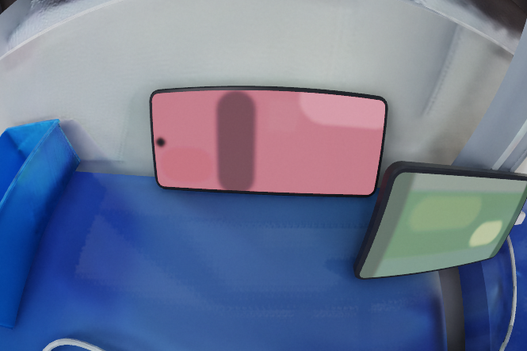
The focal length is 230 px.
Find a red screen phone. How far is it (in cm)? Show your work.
Pixel: (188, 156)
Edges: (265, 194), (269, 86)
Span in the image = sqrt((269 - 265)^2 + (194 - 86)^2) = 108 px
Real span ≈ 7.4 cm
Depth = focal length * real span / span in the image = 230 * 7.4 / 108 = 15.8 cm
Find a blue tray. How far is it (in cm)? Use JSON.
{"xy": [47, 162], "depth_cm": 14.8}
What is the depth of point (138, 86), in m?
0.149
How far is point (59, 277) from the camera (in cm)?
11.9
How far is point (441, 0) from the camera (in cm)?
9.1
